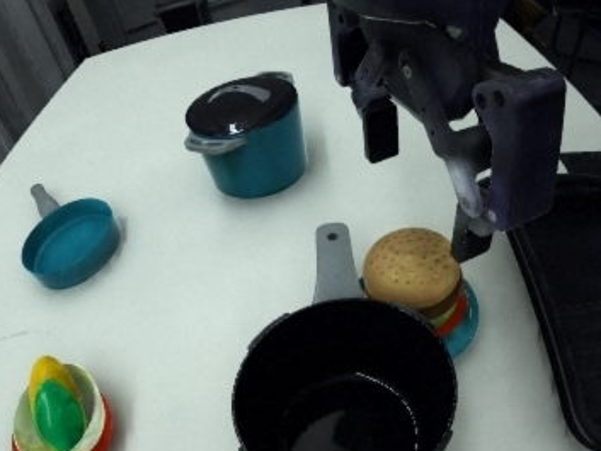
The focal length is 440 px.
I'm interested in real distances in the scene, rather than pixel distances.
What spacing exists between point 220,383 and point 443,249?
0.602ft

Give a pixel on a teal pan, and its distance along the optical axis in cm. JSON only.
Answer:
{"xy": [94, 237], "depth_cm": 44.0}

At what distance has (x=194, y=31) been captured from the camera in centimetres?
88.9

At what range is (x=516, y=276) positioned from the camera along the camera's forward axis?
330mm

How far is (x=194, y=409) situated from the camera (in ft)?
0.955

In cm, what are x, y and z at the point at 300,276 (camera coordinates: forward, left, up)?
(36.6, 0.0, -4.3)

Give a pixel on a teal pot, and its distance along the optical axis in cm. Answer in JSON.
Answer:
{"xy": [242, 167], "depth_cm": 41.1}

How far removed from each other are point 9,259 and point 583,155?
2.215 feet

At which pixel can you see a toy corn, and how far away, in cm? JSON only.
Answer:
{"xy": [48, 383], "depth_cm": 25.0}

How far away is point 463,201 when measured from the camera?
175 millimetres

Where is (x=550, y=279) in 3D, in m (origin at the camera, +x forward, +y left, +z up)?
(0.318, -0.205, -0.042)

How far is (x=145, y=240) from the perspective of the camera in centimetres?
42.7

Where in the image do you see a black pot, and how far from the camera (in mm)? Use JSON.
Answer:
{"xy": [390, 405], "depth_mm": 272}

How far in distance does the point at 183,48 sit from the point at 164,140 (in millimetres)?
359

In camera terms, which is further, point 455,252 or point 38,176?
point 38,176

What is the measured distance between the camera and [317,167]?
0.466 metres

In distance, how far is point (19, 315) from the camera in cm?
37.8

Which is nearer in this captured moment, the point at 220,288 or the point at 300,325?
the point at 300,325

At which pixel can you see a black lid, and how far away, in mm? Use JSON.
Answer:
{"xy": [228, 116], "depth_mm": 395}

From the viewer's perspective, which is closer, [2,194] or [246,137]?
[246,137]

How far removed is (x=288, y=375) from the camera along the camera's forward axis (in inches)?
10.73

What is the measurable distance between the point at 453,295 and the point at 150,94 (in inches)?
23.64
